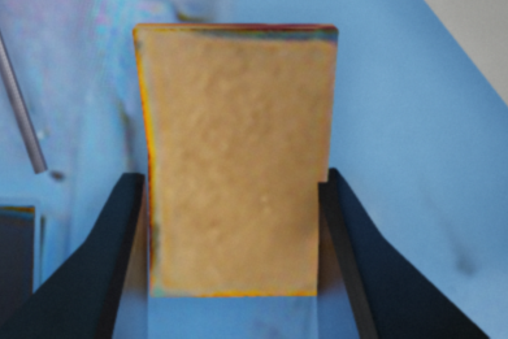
Input: Not the length, the width: how wide is the orange block at [215, 221]? No need to be exact.
Output: 4cm
Input: Give the true size of the orange block at [215, 221] along its longest axis. No need to be exact.
Output: 6cm
Input: What's the camera's distance to the orange block at [215, 221]? No need to be exact.
Output: 19cm
